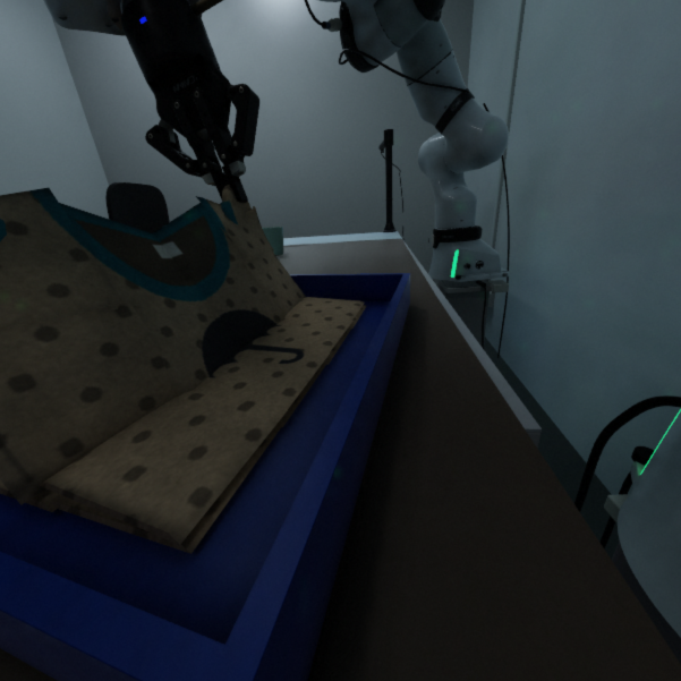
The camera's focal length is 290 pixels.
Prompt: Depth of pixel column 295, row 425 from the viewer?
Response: 16.6 cm

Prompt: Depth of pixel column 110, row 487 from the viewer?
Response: 12.4 cm

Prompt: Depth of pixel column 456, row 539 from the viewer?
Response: 10.8 cm

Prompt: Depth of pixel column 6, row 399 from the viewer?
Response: 12.9 cm

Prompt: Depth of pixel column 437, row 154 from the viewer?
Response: 74.5 cm

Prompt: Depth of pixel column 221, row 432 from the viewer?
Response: 15.2 cm

